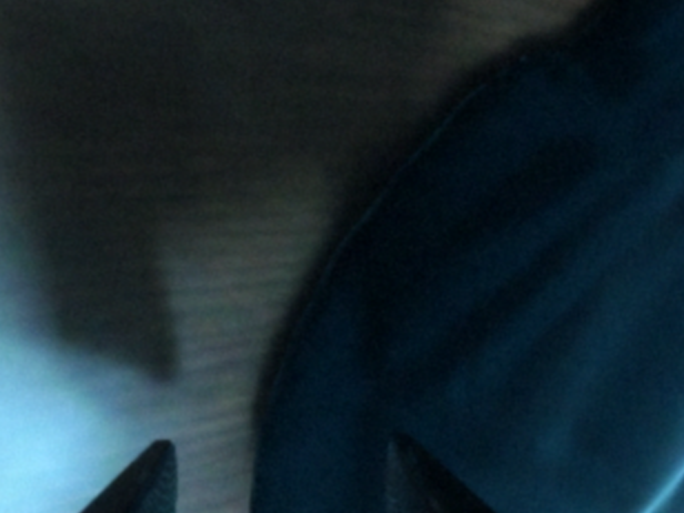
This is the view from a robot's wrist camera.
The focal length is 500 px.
(1) which is nearer, pixel x=189, y=167 or pixel x=625, y=343
Answer in a sentence.
Solution: Pixel x=189, y=167 is closer.
(2) From this vantage point, how far off is pixel x=121, y=12? Roughly is fine. Tell me briefly.
Solution: 8 cm.
(3) In this image, which is closer: pixel x=385, y=21 or pixel x=647, y=185? Answer in a sentence.
Solution: Pretty sure it's pixel x=385, y=21.
